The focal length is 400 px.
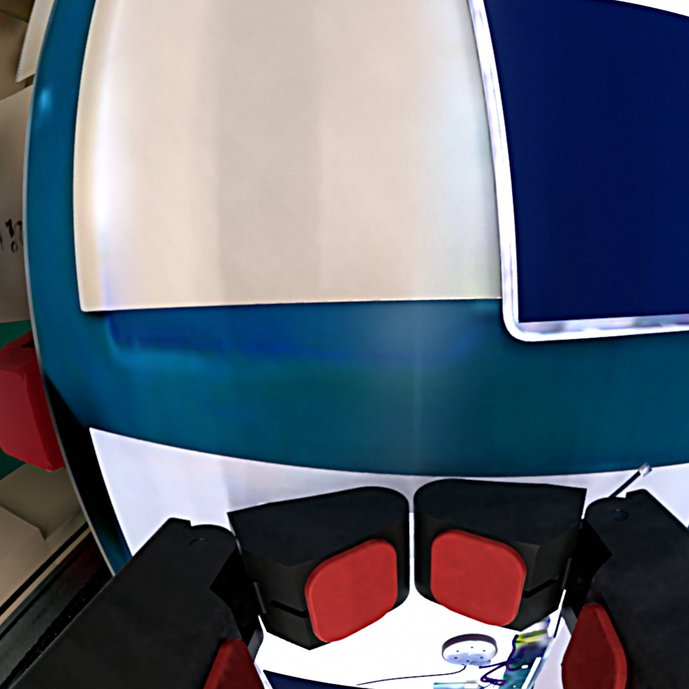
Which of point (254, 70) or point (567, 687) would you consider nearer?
point (567, 687)

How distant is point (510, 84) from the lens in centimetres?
10.8

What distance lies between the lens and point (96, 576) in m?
0.475

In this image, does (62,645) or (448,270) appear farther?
(448,270)

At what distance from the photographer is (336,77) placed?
0.125 m

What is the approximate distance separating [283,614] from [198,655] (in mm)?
43

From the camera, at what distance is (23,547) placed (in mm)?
798

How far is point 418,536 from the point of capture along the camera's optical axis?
0.375 ft

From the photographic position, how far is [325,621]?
0.094m

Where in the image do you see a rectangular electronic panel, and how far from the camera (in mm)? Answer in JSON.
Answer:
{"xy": [628, 81], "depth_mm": 96}

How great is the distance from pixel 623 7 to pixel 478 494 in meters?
0.192

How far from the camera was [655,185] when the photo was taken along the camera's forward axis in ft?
0.343

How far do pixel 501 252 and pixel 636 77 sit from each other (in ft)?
0.299

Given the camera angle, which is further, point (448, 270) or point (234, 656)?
point (448, 270)

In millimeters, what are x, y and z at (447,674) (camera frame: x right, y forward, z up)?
(47, 145, -165)

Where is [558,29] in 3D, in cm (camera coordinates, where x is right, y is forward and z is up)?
(7.6, 9.7, 11.5)

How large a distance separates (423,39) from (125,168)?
13.7 centimetres

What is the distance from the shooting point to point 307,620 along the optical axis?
9.4 cm
